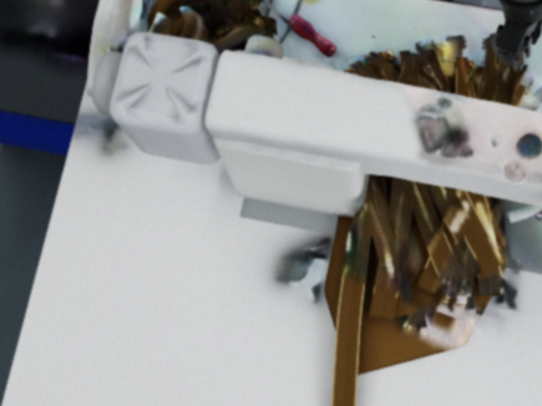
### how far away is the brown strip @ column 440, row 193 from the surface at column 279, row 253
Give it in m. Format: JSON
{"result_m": 0.20}

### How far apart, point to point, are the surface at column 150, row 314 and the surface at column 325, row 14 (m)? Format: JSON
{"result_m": 0.42}

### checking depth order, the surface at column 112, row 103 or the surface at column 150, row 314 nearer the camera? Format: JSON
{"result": "surface at column 112, row 103"}

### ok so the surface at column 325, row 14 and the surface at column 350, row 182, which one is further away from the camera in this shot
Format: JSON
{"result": "surface at column 325, row 14"}

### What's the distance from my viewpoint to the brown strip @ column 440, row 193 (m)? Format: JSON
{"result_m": 1.42}

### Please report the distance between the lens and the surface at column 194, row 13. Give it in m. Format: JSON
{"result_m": 1.45}

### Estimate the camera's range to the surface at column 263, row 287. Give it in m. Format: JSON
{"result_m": 1.44}

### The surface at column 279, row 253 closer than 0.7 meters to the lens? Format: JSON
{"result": false}

